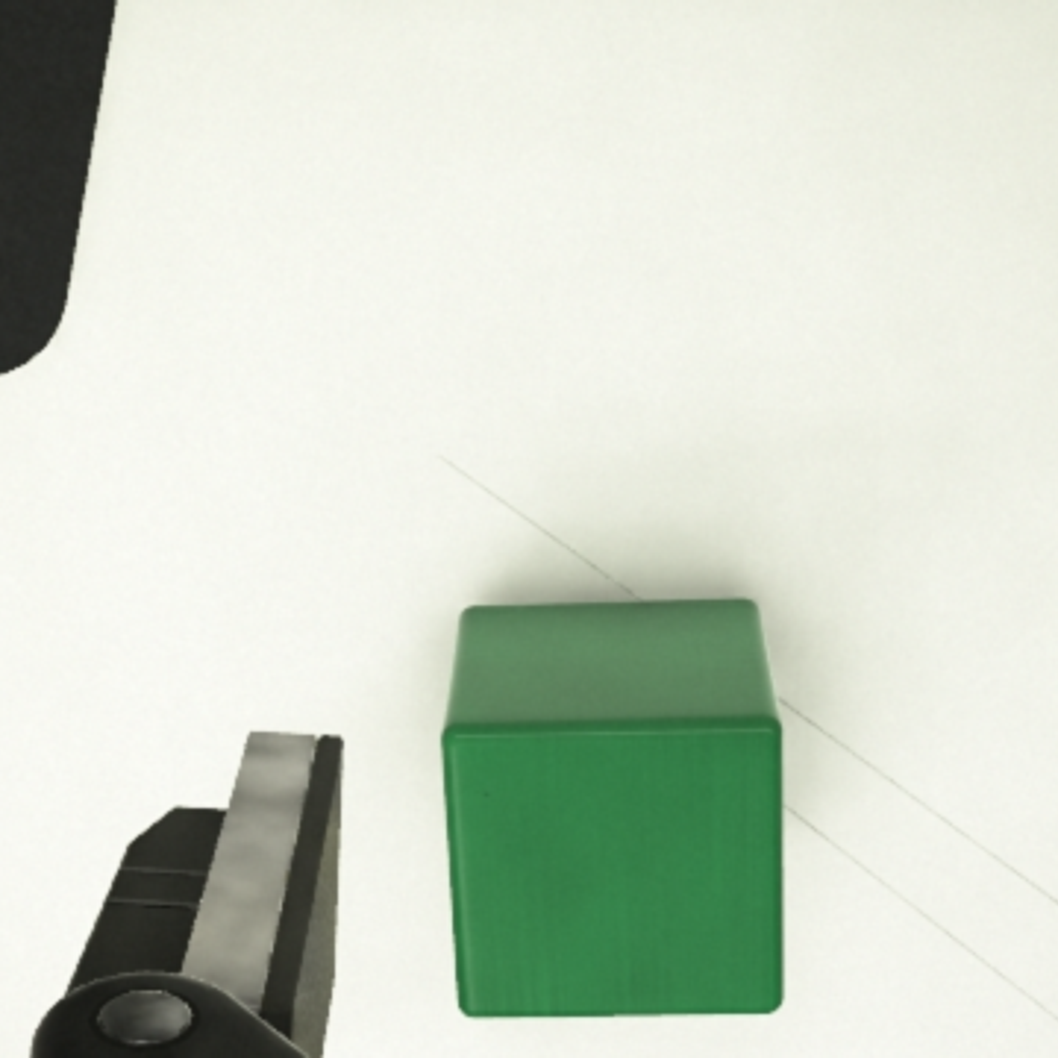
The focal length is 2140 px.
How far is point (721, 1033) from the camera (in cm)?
37.8
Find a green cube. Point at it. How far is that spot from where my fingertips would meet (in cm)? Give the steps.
Where the fingertips would meet: pixel (904, 793), depth ~ 17.2 cm
Green cube: pixel (639, 718), depth ~ 30.6 cm
Ahead = object depth - fingertip depth = 30.6 - 17.2 = 13.4 cm
Right of the fingertips ~ -1.1 cm
Down from the fingertips ~ 0.6 cm
Distance = sqrt(ahead**2 + right**2 + down**2) = sqrt(13.4**2 + (-1.1)**2 + 0.6**2) = 13.5 cm
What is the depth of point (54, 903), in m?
0.38
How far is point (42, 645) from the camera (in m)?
0.36
